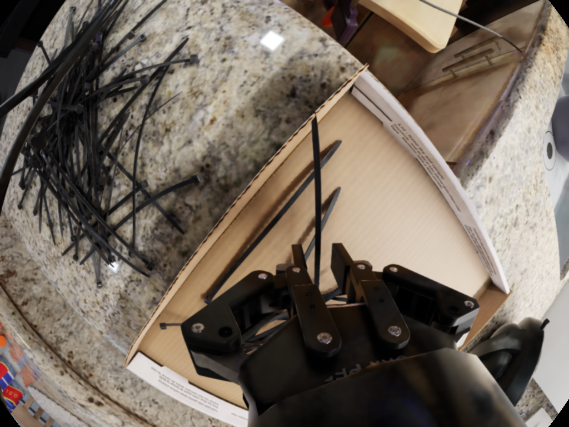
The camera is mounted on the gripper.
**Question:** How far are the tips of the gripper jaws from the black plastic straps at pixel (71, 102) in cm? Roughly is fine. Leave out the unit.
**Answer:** 27

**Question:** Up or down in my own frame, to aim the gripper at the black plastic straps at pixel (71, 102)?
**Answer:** up

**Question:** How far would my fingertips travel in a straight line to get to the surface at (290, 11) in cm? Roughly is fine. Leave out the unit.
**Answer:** 22

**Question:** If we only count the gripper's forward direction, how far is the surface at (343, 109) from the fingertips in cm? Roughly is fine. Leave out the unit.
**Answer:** 4

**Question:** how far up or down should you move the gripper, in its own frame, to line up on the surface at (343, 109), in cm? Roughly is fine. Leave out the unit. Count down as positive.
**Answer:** -11

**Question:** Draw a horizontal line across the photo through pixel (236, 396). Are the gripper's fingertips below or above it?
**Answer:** above

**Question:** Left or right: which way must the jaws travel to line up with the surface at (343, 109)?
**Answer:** right

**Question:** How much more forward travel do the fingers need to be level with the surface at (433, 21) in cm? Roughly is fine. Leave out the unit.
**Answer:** 13

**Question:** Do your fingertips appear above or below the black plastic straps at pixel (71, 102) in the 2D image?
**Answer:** below

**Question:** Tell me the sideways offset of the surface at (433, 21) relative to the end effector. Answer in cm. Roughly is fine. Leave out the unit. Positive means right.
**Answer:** 21

